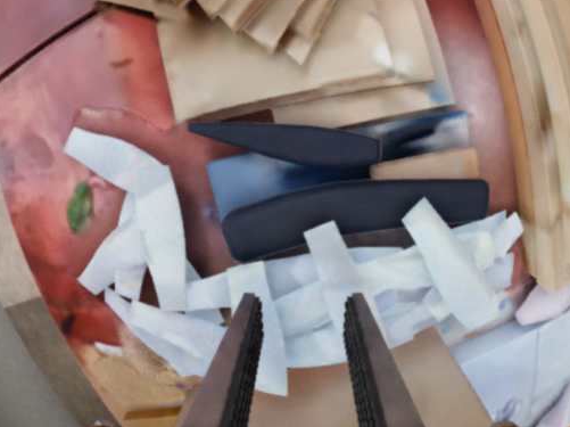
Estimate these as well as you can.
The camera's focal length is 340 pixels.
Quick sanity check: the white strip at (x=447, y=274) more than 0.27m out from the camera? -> No.
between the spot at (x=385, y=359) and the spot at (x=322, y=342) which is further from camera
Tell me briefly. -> Looks like the spot at (x=322, y=342).
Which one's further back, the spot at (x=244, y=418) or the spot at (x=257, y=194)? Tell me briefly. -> Probably the spot at (x=257, y=194).
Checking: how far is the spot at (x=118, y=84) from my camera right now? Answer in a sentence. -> It's 0.18m away.
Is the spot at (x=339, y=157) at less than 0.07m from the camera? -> No.
